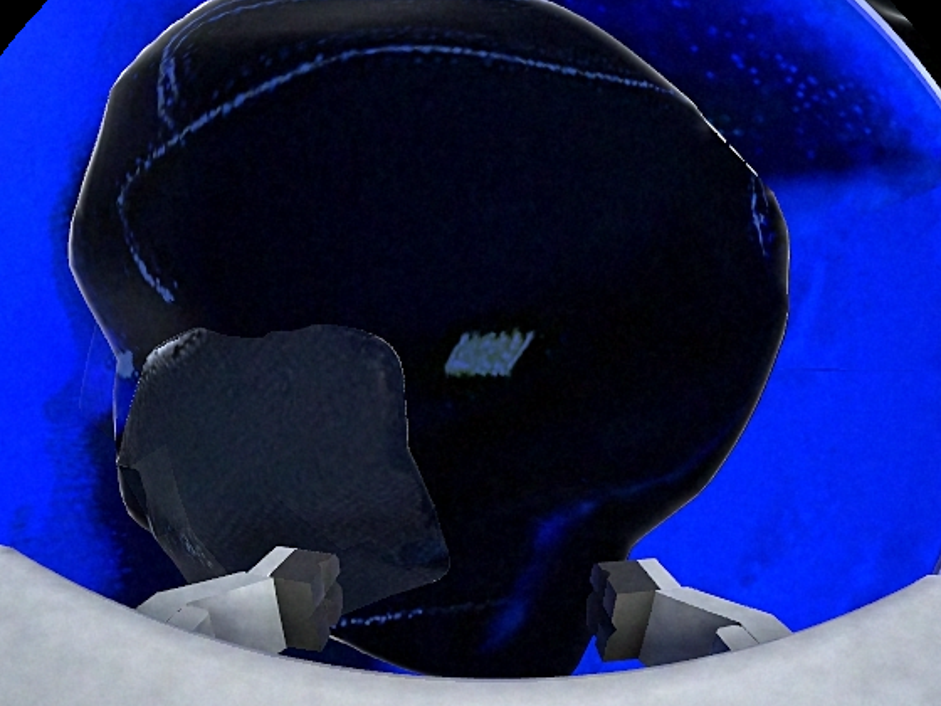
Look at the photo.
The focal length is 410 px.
1. For alignment with point column 802, row 476, how should the TCP move across and up or down in its own frame? Answer in a sentence.
The horizontal and vertical correction to target point column 802, row 476 is 153 mm right and 6 mm up.
2. Along the viewing direction, how far away is point column 797, row 567? Answer in a sentence.
The depth of point column 797, row 567 is 124 mm.
3. How far does point column 797, row 567 sit to either side of the jaws? Answer in a sentence.
The side offset from the fingertips to point column 797, row 567 works out to 140 mm right.
4. lateral/vertical alignment correction for point column 654, row 41
Answer in a sentence.
The alignment correction needed for point column 654, row 41 in the gripper's own frame is 77 mm right and 191 mm up.
